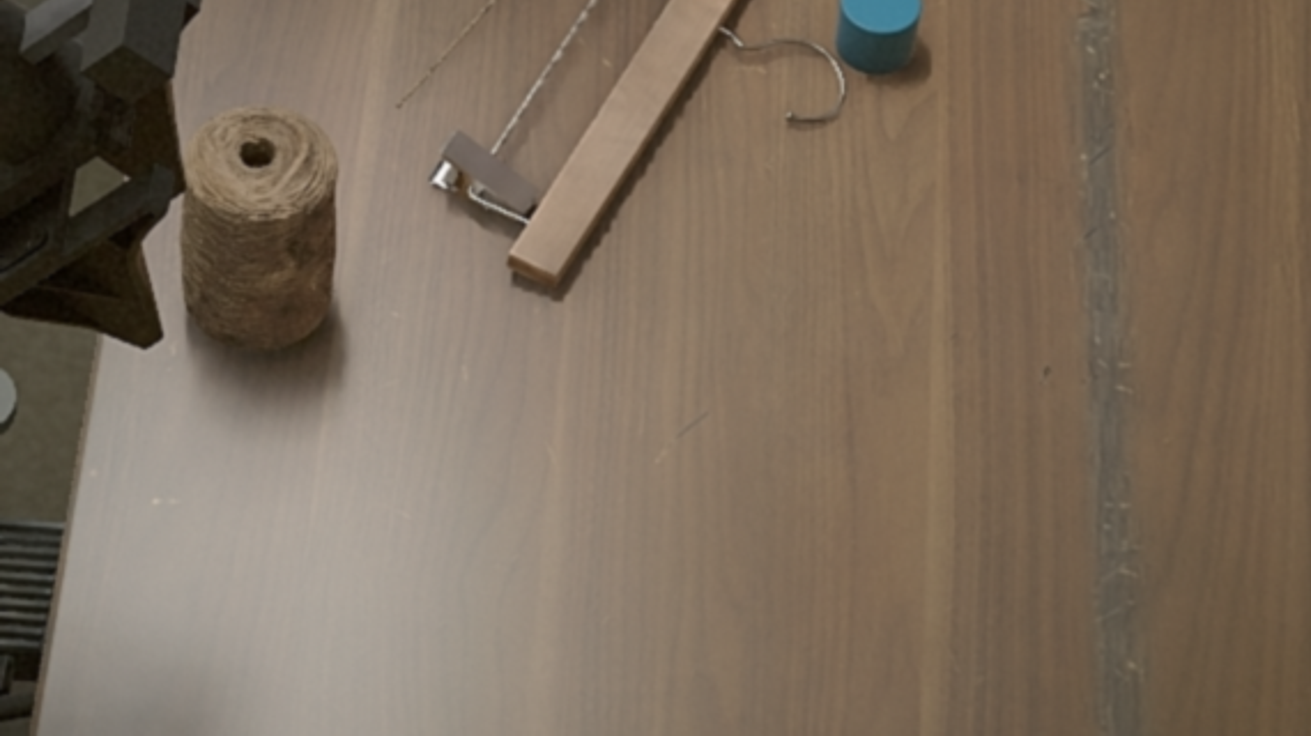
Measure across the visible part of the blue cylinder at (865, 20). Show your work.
True size ≈ 4.0 cm
Opposite edges: (837, 16), (917, 29)
Size in pixels = √((917 − 837)² + (29 − 16)²) = 81 px
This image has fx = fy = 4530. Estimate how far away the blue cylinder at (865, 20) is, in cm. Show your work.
Depth = focal length × true size / size in pixels = 4530 × 4.0 / 81 = 223.7 cm
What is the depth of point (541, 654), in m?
2.02
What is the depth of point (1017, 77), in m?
2.25
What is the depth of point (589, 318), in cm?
213.5
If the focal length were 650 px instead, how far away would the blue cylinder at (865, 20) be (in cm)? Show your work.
Depth = focal length × true size / size in pixels = 650 × 4.0 / 81 = 32.1 cm
